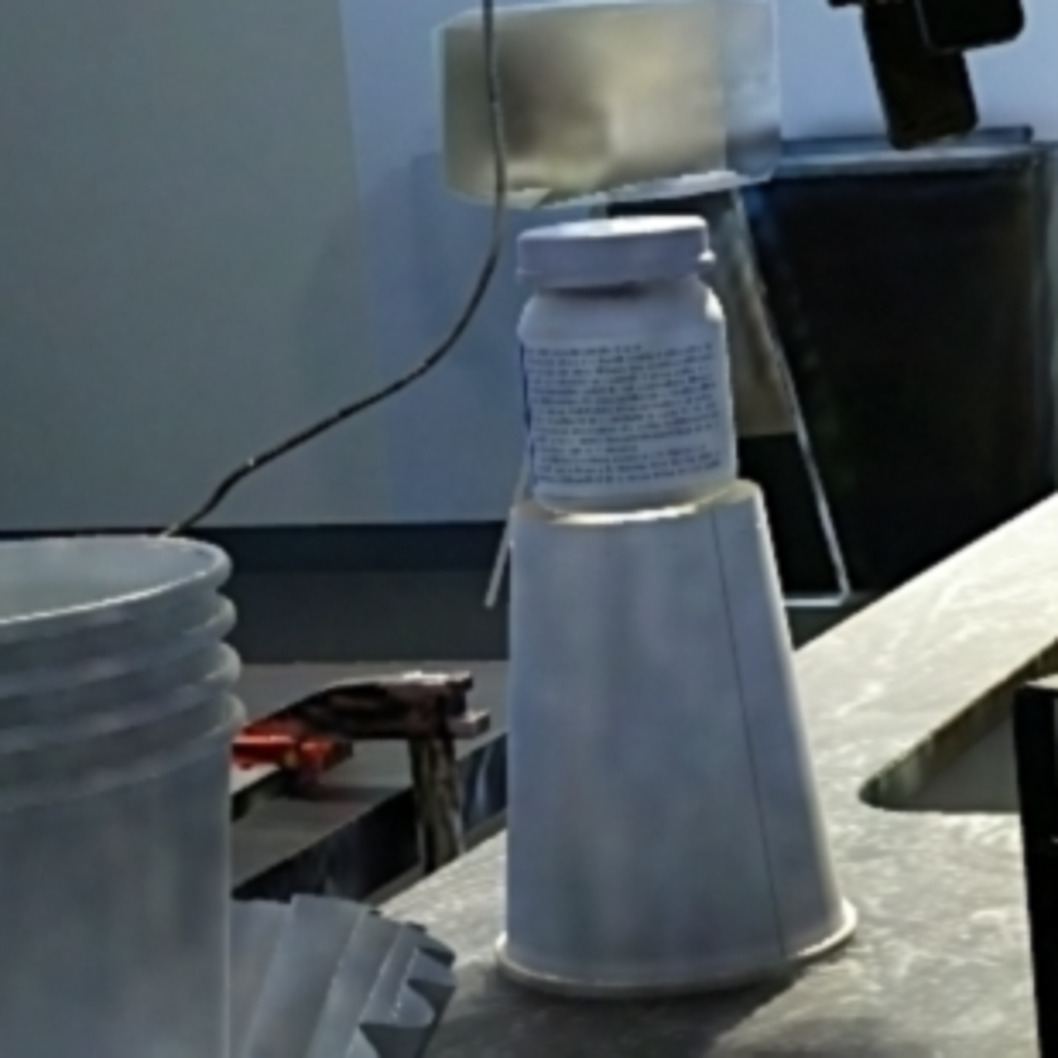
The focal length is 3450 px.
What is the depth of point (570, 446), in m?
0.80
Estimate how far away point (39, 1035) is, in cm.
57.4
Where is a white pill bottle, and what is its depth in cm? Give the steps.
Pixel: (645, 429)
Endpoints: (616, 284), (637, 513)
Size in the image = sqrt((637 - 616)^2 + (513 - 284)^2) = 230 px
True size: about 5.3 cm
Depth = focal length * true size / size in the image = 3450 * 5.3 / 230 = 79.5 cm
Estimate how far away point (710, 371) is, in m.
0.81
